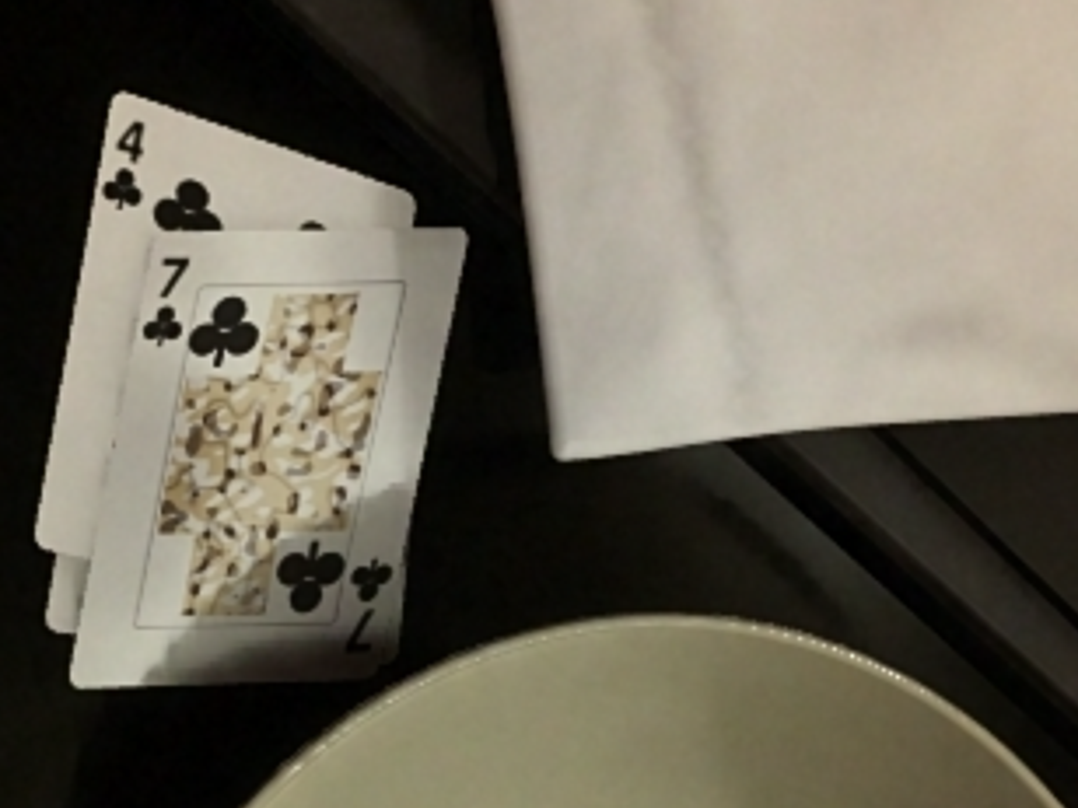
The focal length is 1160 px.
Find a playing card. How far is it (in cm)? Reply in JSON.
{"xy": [260, 470], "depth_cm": 21.1}
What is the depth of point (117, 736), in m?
0.215
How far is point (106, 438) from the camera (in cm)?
21.0
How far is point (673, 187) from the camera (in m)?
0.197
